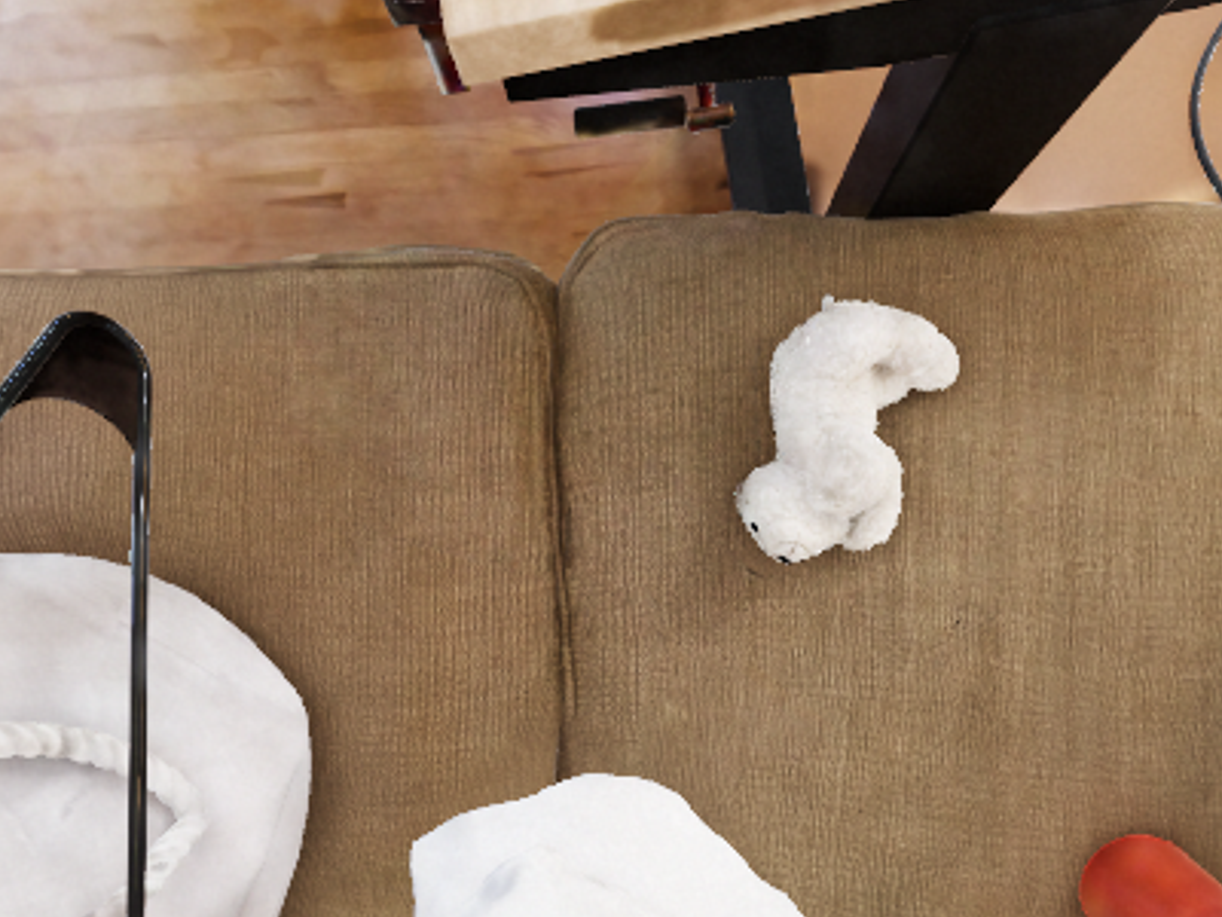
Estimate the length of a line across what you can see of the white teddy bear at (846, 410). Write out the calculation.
True span ≈ 16.9 cm
Edge pixels: (784, 562), (888, 308)
Apparent span = √((888 − 784)² + (562 − 308)²) = 274 px
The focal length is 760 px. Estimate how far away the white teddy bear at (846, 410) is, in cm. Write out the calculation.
Depth = focal length × true span ÷ apparent span = 760 × 16.9 ÷ 274 = 46.9 cm
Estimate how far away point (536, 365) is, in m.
0.575
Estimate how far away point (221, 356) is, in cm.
57.2
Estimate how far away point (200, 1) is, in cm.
114.2
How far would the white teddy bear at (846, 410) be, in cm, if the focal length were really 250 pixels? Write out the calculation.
Depth = focal length × true span ÷ apparent span = 250 × 16.9 ÷ 274 = 15.4 cm
